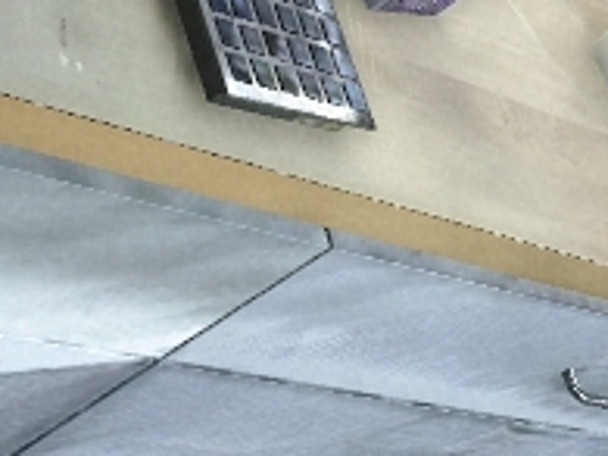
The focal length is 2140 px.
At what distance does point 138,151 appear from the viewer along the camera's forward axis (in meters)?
1.032

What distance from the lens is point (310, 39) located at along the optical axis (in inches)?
44.75

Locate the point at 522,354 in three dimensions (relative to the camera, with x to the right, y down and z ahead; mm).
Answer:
(144, 83, 1409)

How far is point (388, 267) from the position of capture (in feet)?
4.029

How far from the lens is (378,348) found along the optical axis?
1333mm

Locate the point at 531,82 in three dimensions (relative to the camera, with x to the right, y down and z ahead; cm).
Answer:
(14.5, -9.2, 135.9)

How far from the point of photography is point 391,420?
1.449 meters

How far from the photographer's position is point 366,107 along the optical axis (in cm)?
114.5

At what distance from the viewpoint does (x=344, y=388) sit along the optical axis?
54.25 inches

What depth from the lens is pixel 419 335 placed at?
1332mm

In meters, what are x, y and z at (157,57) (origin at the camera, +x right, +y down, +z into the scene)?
(-0.071, -0.083, 1.060)

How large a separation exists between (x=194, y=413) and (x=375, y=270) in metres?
0.183

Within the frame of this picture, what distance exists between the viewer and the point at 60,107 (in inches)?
38.69
